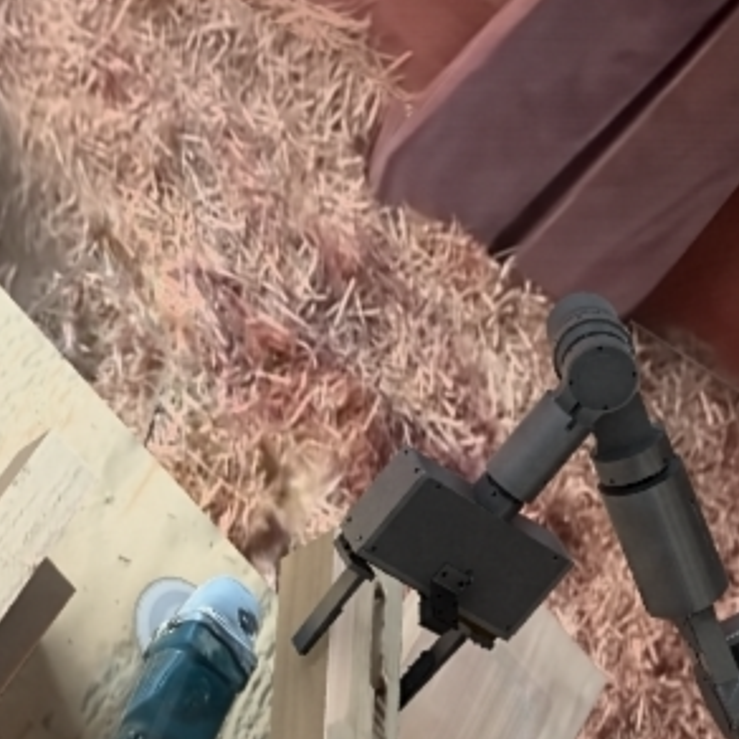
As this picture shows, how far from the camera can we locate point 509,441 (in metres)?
3.411

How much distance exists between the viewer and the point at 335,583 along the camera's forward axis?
343.5 cm

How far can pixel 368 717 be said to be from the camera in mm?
3435

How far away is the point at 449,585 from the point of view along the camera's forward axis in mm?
3429

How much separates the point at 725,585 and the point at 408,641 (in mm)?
284

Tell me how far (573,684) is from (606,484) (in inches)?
13.16

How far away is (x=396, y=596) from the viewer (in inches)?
138.74

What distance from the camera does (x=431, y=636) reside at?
364.4cm

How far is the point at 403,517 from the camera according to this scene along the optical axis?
133.33 inches

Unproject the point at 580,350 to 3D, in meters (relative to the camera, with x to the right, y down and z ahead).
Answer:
(0.159, -0.014, 3.387)

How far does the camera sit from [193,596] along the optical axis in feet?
11.389

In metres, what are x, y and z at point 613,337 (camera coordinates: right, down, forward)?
(0.185, -0.024, 3.403)

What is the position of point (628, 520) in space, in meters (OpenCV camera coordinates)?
(0.200, 0.116, 3.466)

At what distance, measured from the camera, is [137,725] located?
337.2 centimetres
